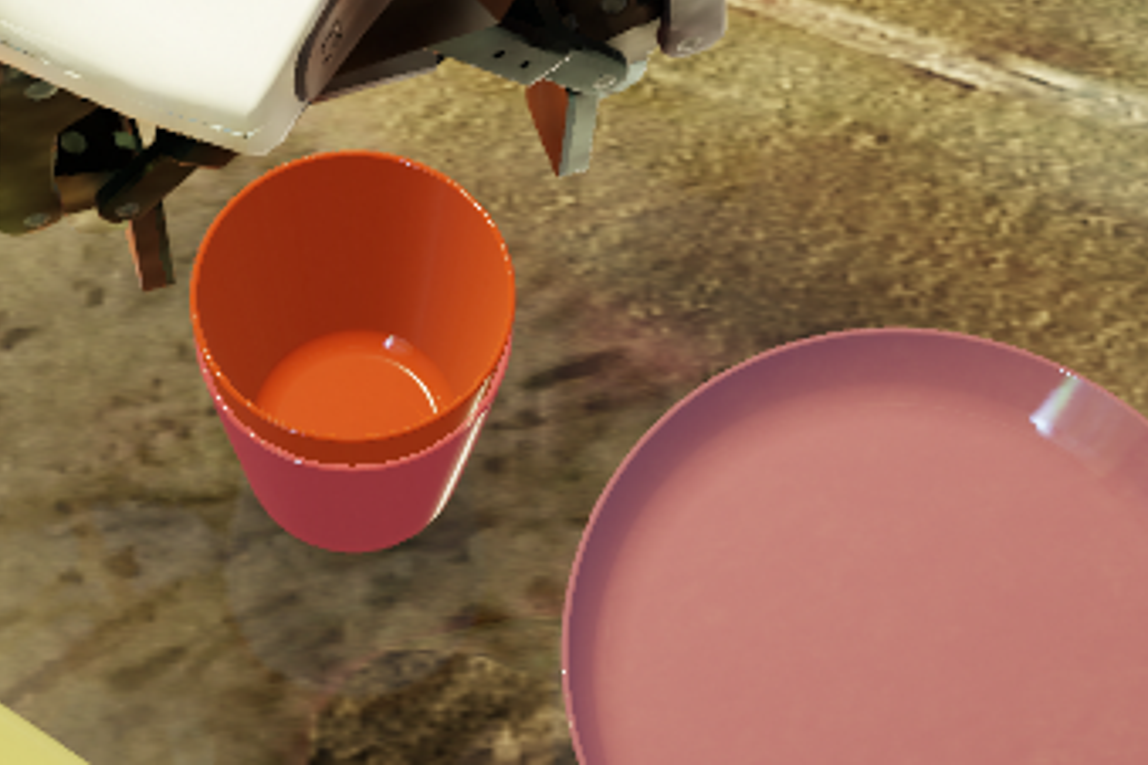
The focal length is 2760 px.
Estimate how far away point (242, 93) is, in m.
0.393
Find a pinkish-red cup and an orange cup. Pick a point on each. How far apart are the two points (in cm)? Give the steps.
Pinkish-red cup: pixel (303, 499), depth ≈ 67.7 cm
Orange cup: pixel (370, 252), depth ≈ 70.3 cm
Offset in the image plane ≈ 6.1 cm
Depth offset = 70.3 − 67.7 = 2.6 cm
Straight-line distance = √(offset in the image plane² + depth offset²) = √(6.1² + 2.6²) = 6.6 cm
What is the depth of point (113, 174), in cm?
54.5
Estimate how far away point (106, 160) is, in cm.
54.5
